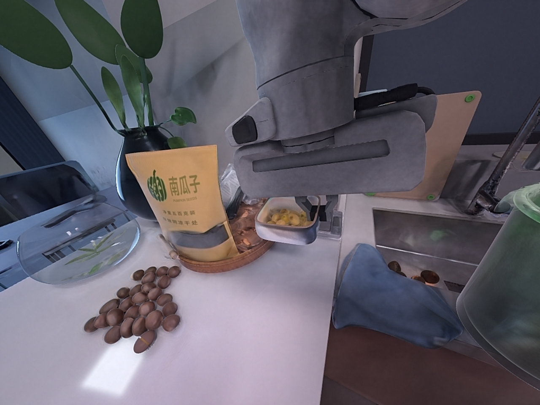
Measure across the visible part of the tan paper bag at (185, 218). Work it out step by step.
Real size ≈ 20.7 cm
Endpoints: (170, 149), (194, 259)
Size in pixels = √((194 − 170)² + (259 − 149)²) = 113 px
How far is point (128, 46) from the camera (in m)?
0.476
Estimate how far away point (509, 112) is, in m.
0.661
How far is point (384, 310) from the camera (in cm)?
34.6
